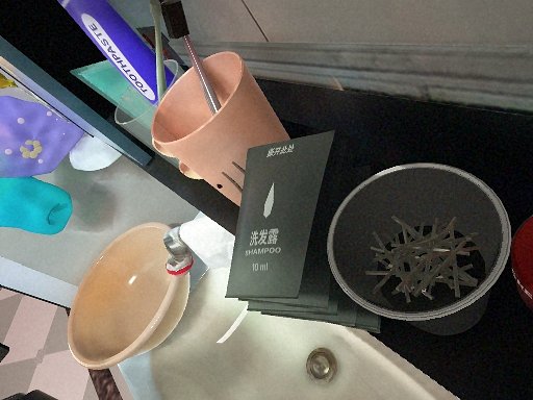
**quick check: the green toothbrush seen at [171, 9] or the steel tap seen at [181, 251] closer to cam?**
green toothbrush

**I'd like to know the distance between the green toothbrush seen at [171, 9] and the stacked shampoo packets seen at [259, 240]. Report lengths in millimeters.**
176

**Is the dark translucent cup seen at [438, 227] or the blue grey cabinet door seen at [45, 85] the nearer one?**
dark translucent cup

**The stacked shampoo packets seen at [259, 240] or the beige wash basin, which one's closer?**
stacked shampoo packets

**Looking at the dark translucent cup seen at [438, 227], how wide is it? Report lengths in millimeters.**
67

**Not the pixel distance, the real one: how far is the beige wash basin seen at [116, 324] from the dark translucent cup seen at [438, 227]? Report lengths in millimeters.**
791

